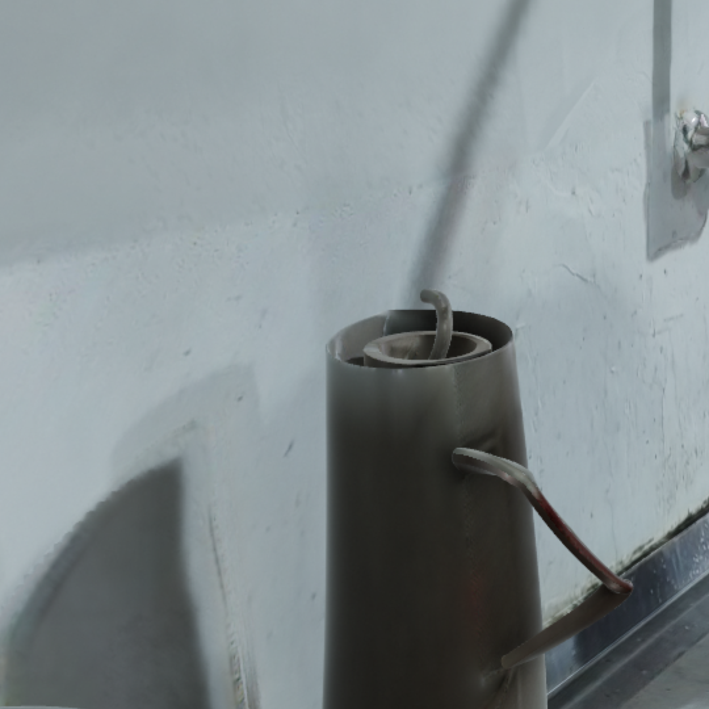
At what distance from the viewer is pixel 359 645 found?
640 mm

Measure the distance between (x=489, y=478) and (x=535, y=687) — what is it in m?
0.095

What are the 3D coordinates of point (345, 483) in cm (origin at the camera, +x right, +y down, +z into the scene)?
(-0.3, 5.0, 63.3)

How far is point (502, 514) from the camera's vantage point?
62.9cm

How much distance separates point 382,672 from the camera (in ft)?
2.080

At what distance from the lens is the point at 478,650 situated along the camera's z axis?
0.629 m

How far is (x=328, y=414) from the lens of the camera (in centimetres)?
64.1

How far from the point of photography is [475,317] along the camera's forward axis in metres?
0.671

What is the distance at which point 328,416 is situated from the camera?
641mm

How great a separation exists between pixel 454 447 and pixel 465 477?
13 mm

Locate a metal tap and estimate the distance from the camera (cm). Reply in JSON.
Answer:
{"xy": [692, 158], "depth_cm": 100.4}

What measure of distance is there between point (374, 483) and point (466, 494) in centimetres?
3.5

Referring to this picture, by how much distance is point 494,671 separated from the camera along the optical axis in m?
0.633

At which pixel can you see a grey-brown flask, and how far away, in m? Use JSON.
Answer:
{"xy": [426, 448], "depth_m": 0.613}

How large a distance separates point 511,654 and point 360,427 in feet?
0.350

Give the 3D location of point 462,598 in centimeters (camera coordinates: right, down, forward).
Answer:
(4.2, 9.4, 62.3)
